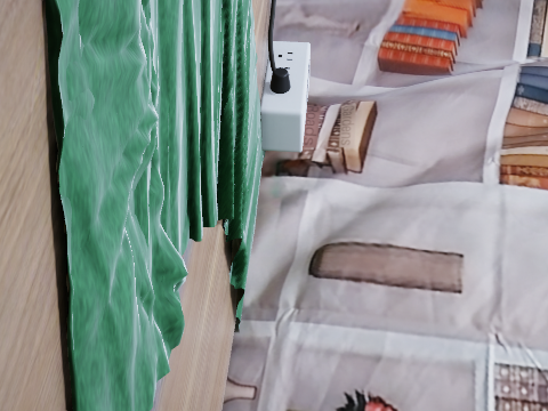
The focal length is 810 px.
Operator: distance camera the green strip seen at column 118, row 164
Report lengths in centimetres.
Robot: 32.9
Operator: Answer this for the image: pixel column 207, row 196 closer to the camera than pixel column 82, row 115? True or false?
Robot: false
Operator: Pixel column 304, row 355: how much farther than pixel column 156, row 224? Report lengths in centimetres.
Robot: 38.4
